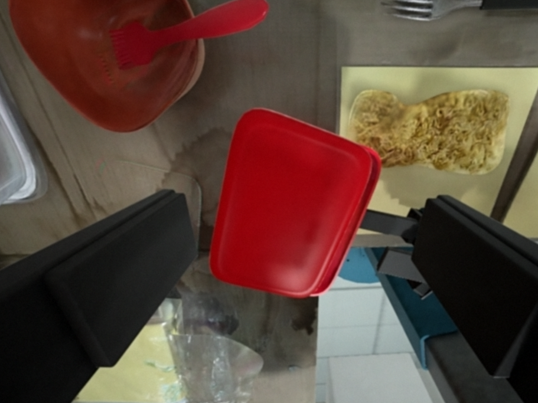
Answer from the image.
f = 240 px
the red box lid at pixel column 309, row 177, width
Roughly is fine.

About 11 cm across.

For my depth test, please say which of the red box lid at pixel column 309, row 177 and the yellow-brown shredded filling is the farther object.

The yellow-brown shredded filling is the more distant one.

